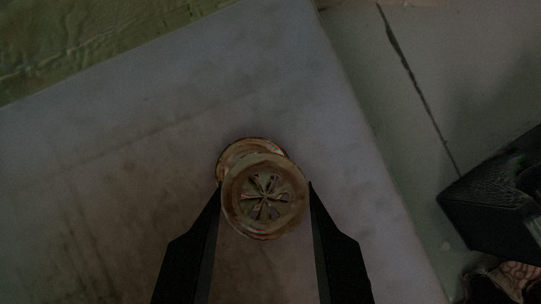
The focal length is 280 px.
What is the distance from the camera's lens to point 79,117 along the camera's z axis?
0.485 feet

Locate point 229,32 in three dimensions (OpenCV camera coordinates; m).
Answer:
(-0.022, -0.064, 0.150)

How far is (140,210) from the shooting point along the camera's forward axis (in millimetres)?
147

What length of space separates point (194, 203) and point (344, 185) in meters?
0.080

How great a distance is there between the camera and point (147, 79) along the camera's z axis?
14.9 cm

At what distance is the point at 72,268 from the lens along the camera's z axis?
0.146m

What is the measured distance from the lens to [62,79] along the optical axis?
148 mm

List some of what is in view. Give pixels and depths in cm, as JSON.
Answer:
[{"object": "slotted disc", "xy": [277, 165], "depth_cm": 11.8}]

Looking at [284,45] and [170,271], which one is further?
[284,45]

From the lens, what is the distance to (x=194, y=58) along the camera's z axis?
0.149m

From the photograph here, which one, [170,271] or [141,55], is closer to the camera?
[170,271]

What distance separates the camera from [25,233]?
0.146m

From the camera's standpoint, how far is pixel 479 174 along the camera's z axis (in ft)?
0.815

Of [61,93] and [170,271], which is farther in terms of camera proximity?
[61,93]

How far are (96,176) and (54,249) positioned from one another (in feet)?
0.142

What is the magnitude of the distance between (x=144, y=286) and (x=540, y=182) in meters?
0.283

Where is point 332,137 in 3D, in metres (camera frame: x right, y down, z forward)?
(0.033, -0.008, 0.148)
